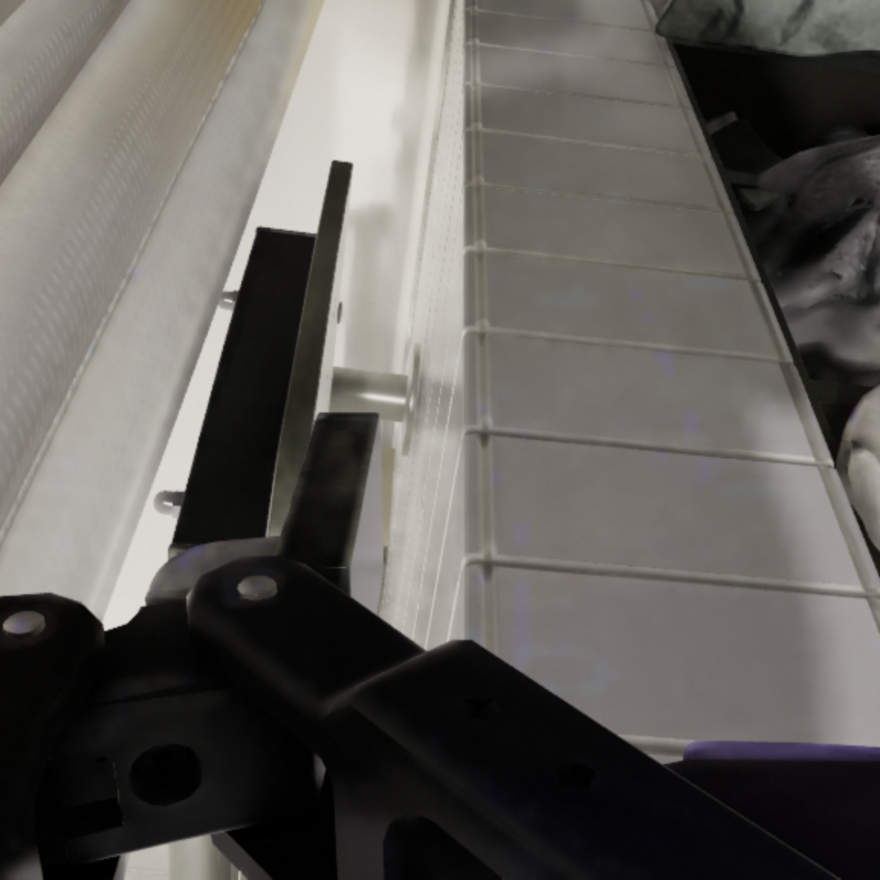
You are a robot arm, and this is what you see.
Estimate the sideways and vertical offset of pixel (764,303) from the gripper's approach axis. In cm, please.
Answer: 9.9 right, 12.5 down
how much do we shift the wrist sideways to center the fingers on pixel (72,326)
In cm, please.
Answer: 19.8 left
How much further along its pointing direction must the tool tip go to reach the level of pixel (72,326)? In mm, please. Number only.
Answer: 365
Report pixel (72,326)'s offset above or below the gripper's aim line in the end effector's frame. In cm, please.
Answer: 11.8 down
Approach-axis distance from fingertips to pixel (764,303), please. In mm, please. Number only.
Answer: 413
